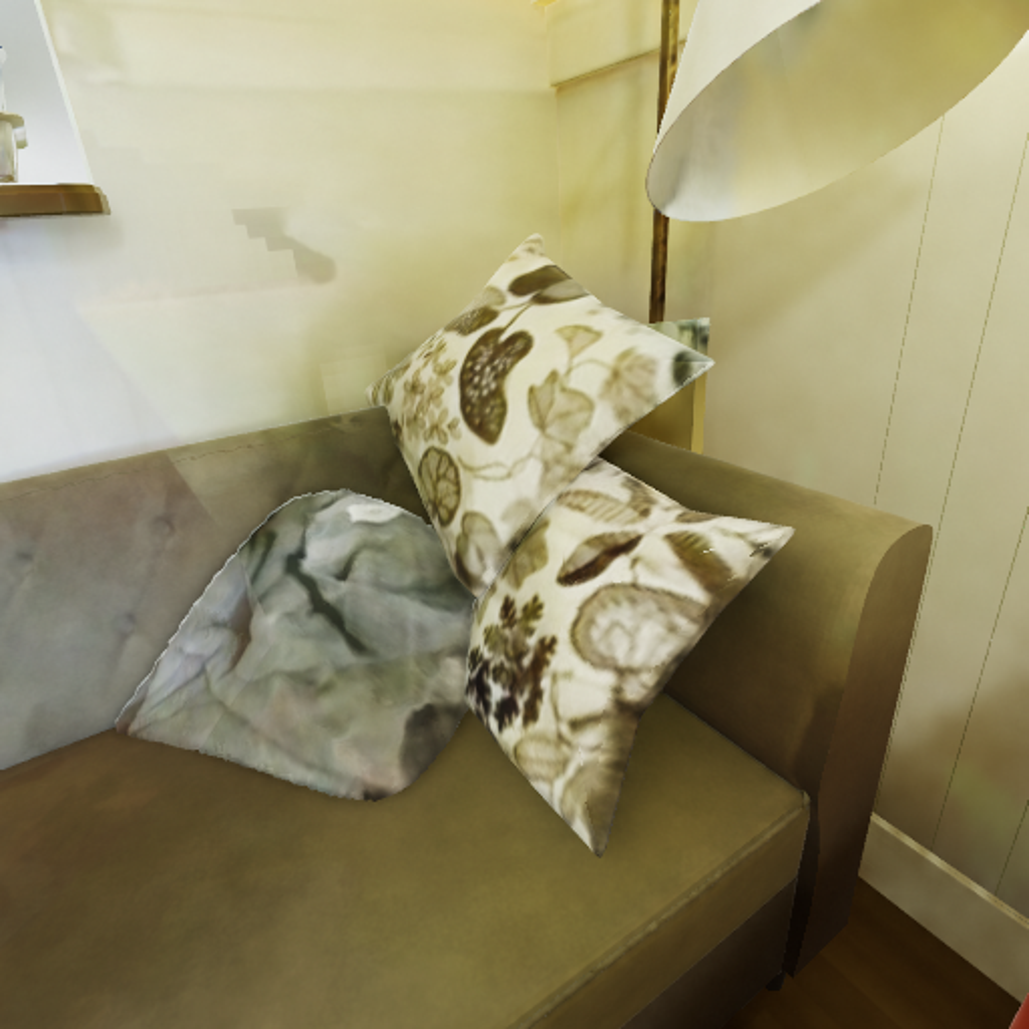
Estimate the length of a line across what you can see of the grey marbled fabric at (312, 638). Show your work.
Physical size ≈ 38.3 cm
Endpoints: (273, 776), (355, 494)
Apparent size = √((355 - 273)² + (776 - 494)²) = 294 px
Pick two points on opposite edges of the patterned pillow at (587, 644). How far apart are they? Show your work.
Physical size ≈ 32.9 cm
Endpoints: (516, 765), (673, 500)
Apparent size = √((673 - 516)² + (765 - 500)²) = 308 px
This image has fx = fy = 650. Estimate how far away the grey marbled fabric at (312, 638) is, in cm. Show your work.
Depth = focal length × physical size / apparent size = 650 × 38.3 / 294 = 84.7 cm
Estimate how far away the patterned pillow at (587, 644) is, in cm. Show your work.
Depth = focal length × physical size / apparent size = 650 × 32.9 / 308 = 69.4 cm
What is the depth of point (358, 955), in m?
0.529
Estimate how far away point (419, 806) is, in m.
0.663
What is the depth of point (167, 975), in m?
0.525
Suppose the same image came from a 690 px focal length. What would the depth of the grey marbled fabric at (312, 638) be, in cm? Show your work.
Depth = focal length × physical size / apparent size = 690 × 38.3 / 294 = 89.9 cm
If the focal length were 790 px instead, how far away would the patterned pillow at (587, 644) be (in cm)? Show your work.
Depth = focal length × physical size / apparent size = 790 × 32.9 / 308 = 84.4 cm
